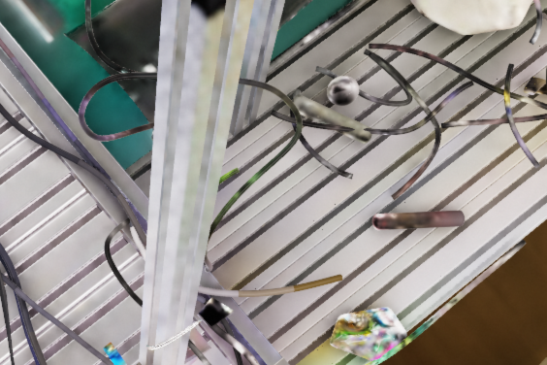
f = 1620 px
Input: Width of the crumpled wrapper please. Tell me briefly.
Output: Close to 0.06 m.
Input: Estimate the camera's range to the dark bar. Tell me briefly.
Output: Looks like 1.58 m.
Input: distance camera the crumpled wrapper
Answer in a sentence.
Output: That's 1.53 m.
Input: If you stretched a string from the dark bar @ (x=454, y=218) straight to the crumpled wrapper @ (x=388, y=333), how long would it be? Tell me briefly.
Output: roughly 0.14 m
